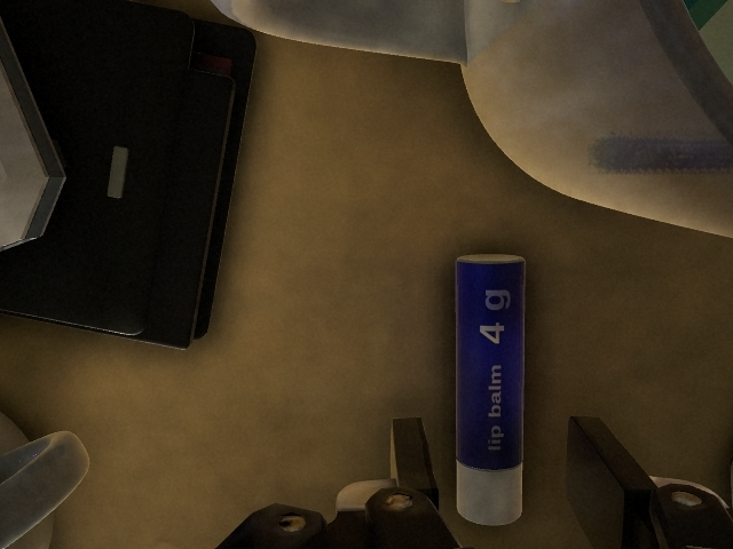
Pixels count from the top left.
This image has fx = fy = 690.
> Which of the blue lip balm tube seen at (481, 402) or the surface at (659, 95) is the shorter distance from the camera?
surface at (659, 95)
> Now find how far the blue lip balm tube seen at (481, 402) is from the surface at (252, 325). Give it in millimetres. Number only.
63
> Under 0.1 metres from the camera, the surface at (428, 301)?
no
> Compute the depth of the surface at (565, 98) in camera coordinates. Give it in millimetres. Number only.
90
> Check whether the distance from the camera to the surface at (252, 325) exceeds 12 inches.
no
